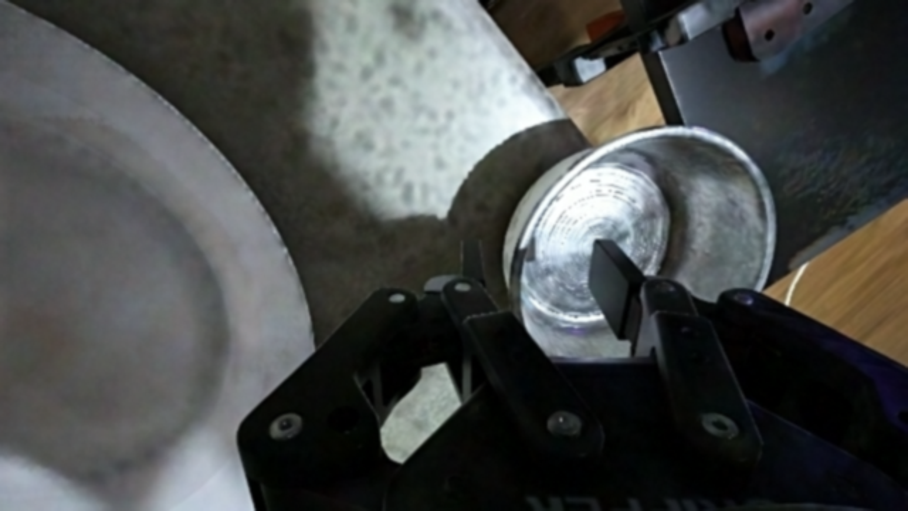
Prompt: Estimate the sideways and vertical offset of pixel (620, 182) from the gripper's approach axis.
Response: Right by 4.5 cm; up by 2.0 cm.

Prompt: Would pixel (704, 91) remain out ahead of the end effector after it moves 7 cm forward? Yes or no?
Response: Yes.

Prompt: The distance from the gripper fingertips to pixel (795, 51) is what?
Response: ~23.7 cm.

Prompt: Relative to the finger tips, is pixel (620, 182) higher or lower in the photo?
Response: Higher.

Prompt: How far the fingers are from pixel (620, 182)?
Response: ~6.5 cm.

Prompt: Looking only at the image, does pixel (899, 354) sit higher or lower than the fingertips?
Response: Lower.

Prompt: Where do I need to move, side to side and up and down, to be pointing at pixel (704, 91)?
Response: Right by 12.0 cm; up by 5.5 cm.

